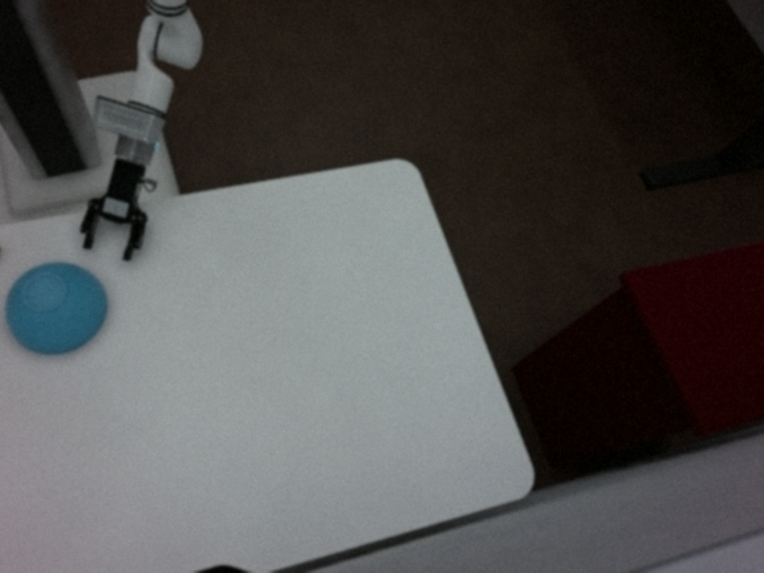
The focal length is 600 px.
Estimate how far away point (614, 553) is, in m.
0.270
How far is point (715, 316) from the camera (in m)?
1.158
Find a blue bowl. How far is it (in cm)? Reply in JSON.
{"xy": [43, 293], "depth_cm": 85.6}
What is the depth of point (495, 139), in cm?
208.4
